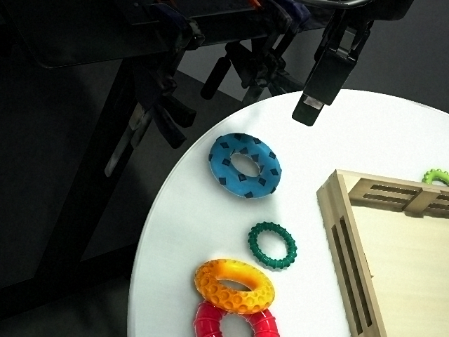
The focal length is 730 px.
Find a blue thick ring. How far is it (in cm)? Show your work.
Position in the image: (269, 181)
Opposite edges: (210, 149), (279, 181)
Apparent size = √((279 - 210)² + (181 - 149)²) = 76 px
True size ≈ 9.6 cm
Depth = focal length · true size / apparent size = 730 · 9.6 / 76 = 92.2 cm
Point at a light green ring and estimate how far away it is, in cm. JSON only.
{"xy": [433, 173], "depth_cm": 106.7}
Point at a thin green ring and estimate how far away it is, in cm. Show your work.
Position in the image: (285, 260)
Opposite edges: (254, 226), (290, 263)
Apparent size = √((290 - 254)² + (263 - 226)²) = 52 px
True size ≈ 6.1 cm
Depth = focal length · true size / apparent size = 730 · 6.1 / 52 = 85.6 cm
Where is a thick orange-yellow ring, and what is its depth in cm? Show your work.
Position in the image: (238, 299)
Opposite edges: (195, 273), (274, 299)
Apparent size = √((274 - 195)² + (299 - 273)²) = 83 px
True size ≈ 8.9 cm
Depth = focal length · true size / apparent size = 730 · 8.9 / 83 = 78.3 cm
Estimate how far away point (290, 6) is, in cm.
112.2
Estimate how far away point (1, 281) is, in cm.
186.6
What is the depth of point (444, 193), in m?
0.990
